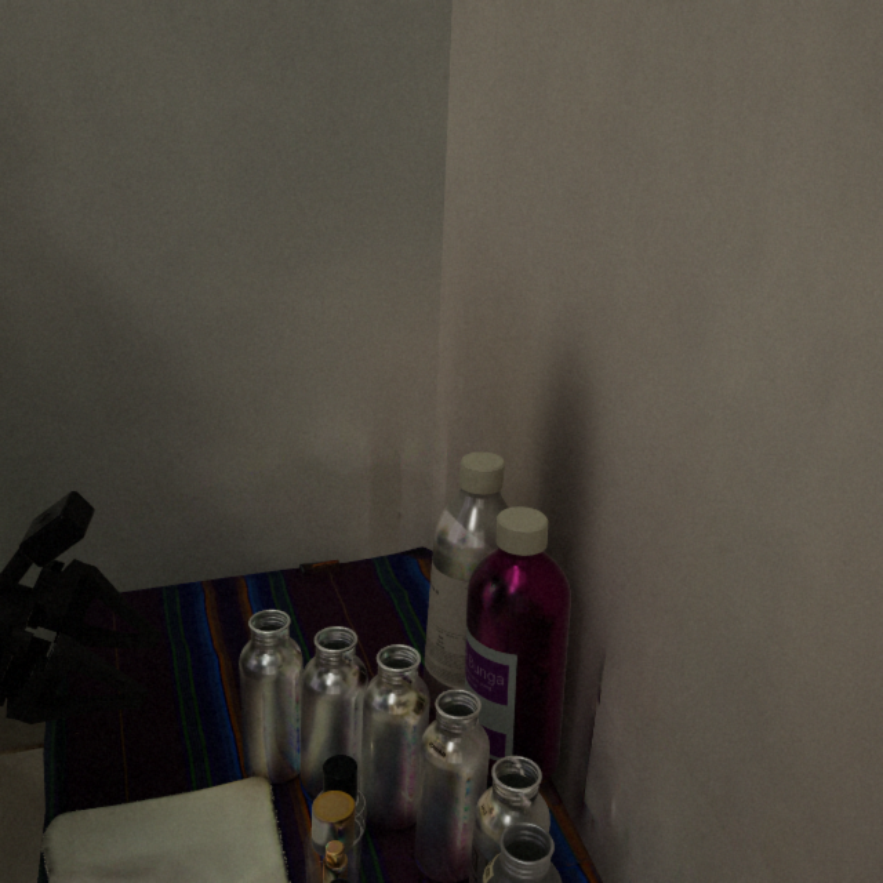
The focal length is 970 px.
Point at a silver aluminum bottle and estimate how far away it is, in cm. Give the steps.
Location: (271, 725)
Edge pixels: (271, 609), (271, 783)
Size in pixels = 783 − 609 = 174 px
True size ≈ 15.5 cm
Depth = focal length × true size ÷ size in pixels = 970 × 15.5 ÷ 174 = 86.4 cm
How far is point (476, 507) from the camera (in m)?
0.869
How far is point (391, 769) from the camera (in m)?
0.785
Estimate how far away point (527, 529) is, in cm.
77.3
